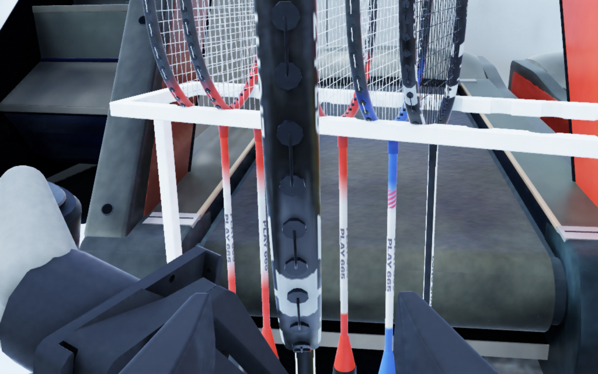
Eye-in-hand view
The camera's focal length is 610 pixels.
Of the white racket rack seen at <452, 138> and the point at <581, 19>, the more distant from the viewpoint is the point at <581, 19>.
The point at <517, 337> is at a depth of 1.040 meters.
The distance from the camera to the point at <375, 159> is 1.455 meters.
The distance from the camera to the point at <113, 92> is 1.084 meters.
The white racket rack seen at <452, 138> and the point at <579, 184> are 0.869 meters apart.
